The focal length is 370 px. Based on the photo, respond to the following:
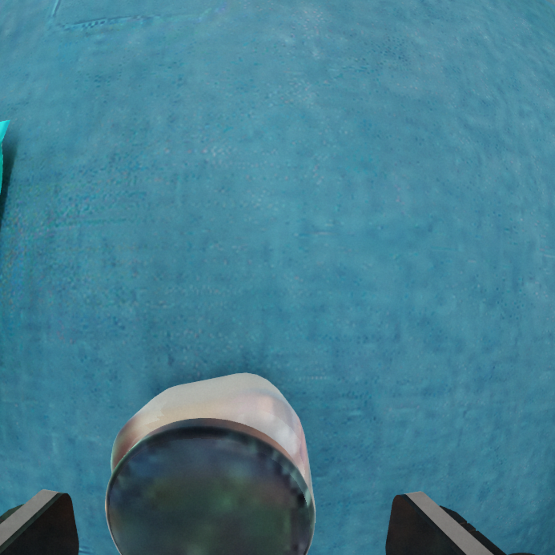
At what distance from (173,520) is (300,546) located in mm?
40

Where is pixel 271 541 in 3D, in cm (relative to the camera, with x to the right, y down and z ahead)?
(0.0, 7.7, 8.8)

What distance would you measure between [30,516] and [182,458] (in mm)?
44

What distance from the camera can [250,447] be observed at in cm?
9.1

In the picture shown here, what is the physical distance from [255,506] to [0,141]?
0.748 ft

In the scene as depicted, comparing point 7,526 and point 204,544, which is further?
point 204,544

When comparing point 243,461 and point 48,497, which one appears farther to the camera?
point 243,461

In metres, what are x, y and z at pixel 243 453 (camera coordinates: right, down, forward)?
(-0.008, 0.047, 0.090)

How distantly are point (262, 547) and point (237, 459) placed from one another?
0.03 meters

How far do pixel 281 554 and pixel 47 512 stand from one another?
0.227 ft

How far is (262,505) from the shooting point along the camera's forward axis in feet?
0.29

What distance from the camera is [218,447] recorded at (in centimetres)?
9.0

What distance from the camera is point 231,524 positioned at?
8.8cm

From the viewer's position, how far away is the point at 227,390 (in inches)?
5.20

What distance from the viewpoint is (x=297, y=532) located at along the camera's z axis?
8.9 centimetres

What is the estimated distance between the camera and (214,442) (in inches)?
3.54

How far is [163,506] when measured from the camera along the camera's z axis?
0.282ft

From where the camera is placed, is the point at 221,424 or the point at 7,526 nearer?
the point at 7,526

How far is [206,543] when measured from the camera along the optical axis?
8.6cm

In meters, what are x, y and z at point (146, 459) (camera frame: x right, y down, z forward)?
(-0.035, 0.050, 0.087)
